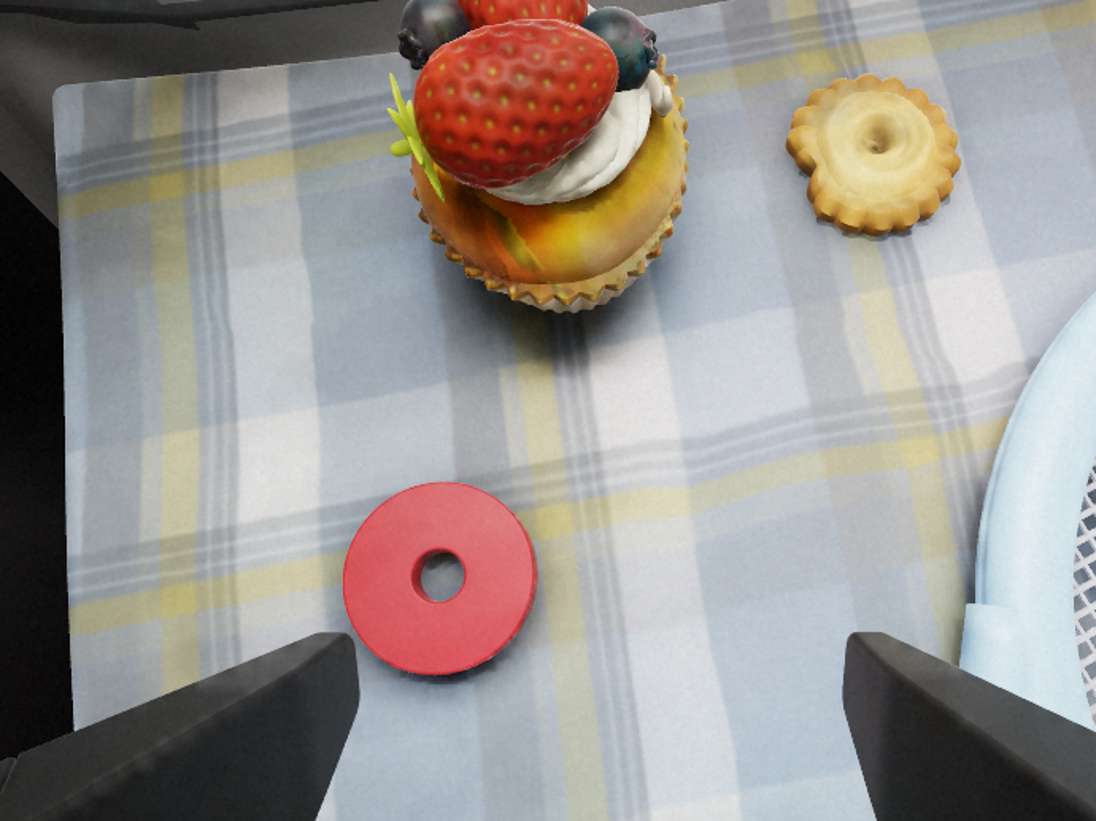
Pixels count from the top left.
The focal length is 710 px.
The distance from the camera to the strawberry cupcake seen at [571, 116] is 12 cm.
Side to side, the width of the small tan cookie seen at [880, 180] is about 4 cm.
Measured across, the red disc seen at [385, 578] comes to 4 cm.
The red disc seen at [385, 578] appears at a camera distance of 16 cm.
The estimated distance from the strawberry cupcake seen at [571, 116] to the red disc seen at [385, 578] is 11 cm.
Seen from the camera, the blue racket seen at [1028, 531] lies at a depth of 15 cm.
